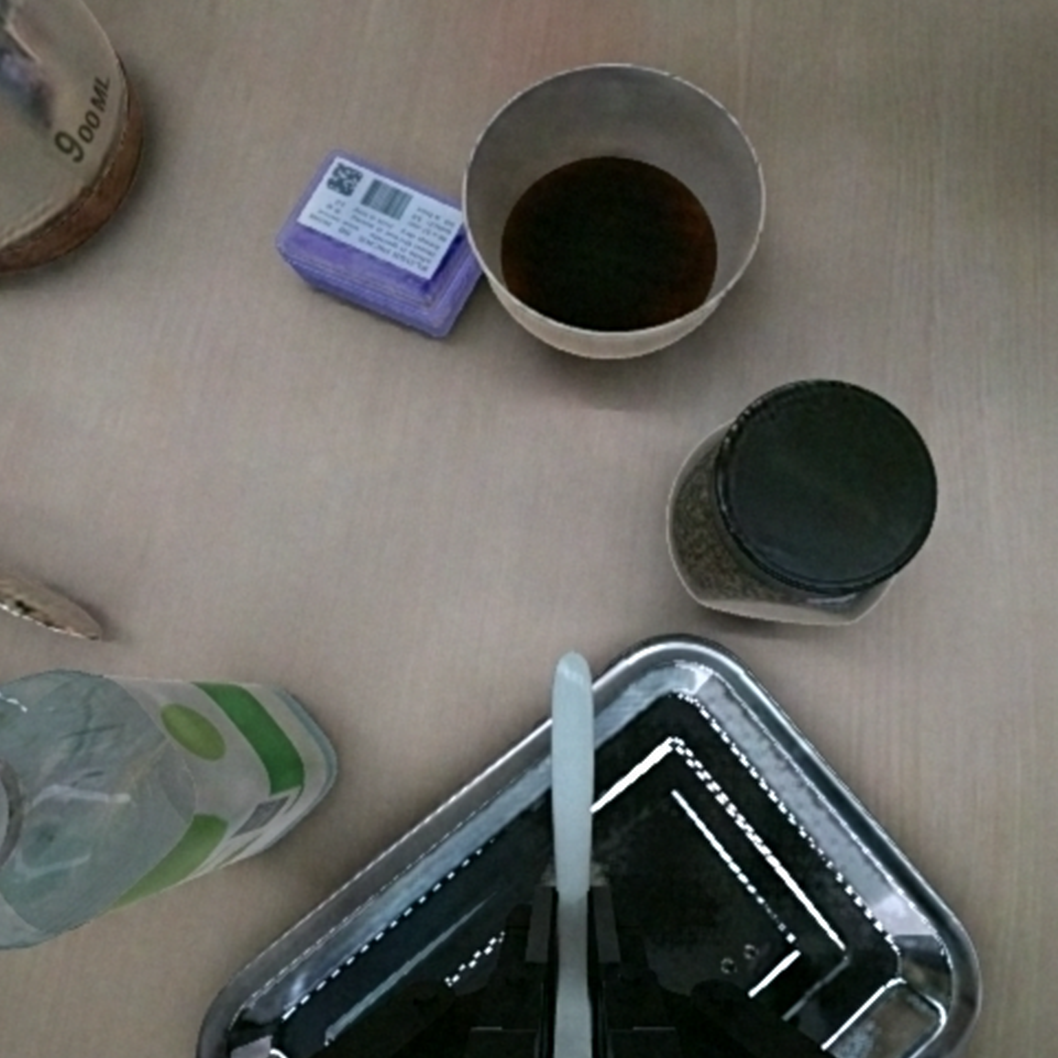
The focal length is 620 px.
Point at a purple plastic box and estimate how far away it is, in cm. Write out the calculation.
Position in the image: (401, 267)
Endpoints: (297, 204), (474, 282)
Size in pixels = sqrt((474 - 297)^2 + (282 - 204)^2) = 193 px
Real size ≈ 8.2 cm
Distance = focal length * real size / size in pixels = 620 * 8.2 / 193 = 26.3 cm
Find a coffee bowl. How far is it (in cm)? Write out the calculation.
Position in the image: (647, 194)
Endpoints: (506, 309), (714, 101)
Size in pixels = sqrt((714 - 506)^2 + (309 - 101)^2) = 294 px
Real size ≈ 12.0 cm
Distance = focal length * real size / size in pixels = 620 * 12.0 / 294 = 25.3 cm
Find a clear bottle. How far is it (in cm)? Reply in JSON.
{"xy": [159, 753], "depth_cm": 16.6}
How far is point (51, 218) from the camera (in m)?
0.276
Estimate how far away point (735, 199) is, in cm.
26.0
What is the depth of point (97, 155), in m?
0.276
